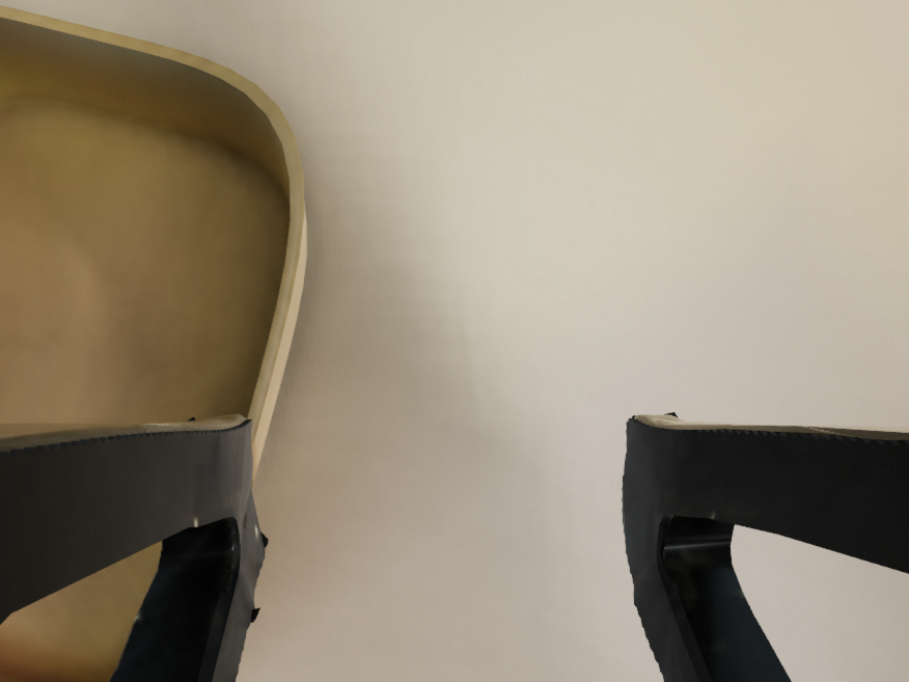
How far to the left or right of where the gripper is pointing is point (449, 673)? (in millimetres) Return JSON. Positive means left.
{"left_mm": -12}
Where's point (764, 229) relative to you, gripper frame, all three ways? (in millimetres) Return JSON. Count left and down and forward as positive.
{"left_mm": -92, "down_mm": -8, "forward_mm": 127}
Up or down in my own frame, to aim at point (449, 673)? Return JSON.
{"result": "down"}
How much more must the gripper move forward for its fingers to be level with point (449, 673)? (in millimetres) Return JSON.
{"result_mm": 96}
